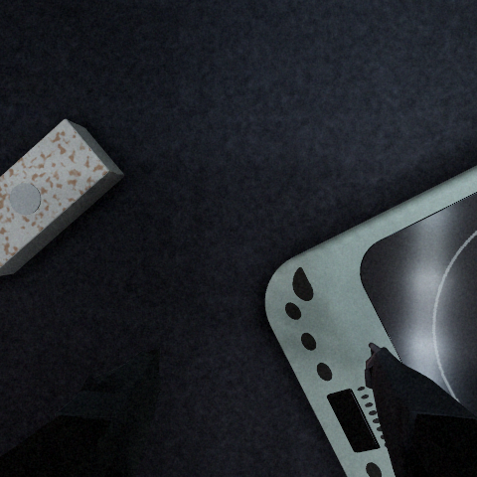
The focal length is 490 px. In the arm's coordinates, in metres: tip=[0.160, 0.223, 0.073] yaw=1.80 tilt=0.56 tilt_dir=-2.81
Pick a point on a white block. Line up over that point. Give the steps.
White block: pixel (59, 166)
Going straight down, the gripper lands at: (274, 305)
Error right in the image ≈ -0.094 m
Error up in the image ≈ 0.060 m
Image right, in the arm's axes = (cos(yaw), sin(yaw)) = (cos(1.80), sin(1.80)) = (-0.227, 0.974)
Image up, in the arm's axes = (-sin(yaw), cos(yaw)) = (-0.974, -0.227)
Move = error right * image right + error up * image up = -0.094 * (-0.227, 0.974) + 0.060 * (-0.974, -0.227) = (-0.037, -0.105) m
Target = tip + move = (0.160, 0.223) + (-0.037, -0.105) = (0.123, 0.118) m
Distance to move = sqrt((-0.037)^2 + (-0.105)^2) = 0.111 m
Lined up before moving (within 0.02 m)? 0.111 >= 0.02, so no
